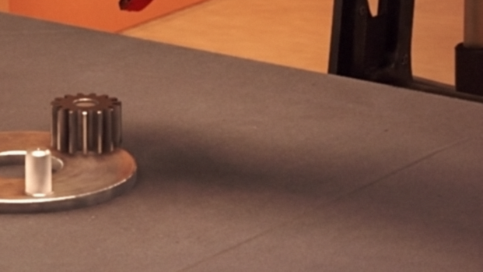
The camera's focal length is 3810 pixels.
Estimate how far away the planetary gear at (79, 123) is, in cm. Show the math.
Actual span ~ 4.2 cm
Endpoints: (50, 123), (121, 123)
Span in pixels = 121 - 50 = 71 px
Distance from the camera = focal length * actual span / span in pixels = 3810 * 4.2 / 71 = 225.4 cm
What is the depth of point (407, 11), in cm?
280.3
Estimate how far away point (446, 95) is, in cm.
276.5
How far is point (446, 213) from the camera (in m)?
2.152
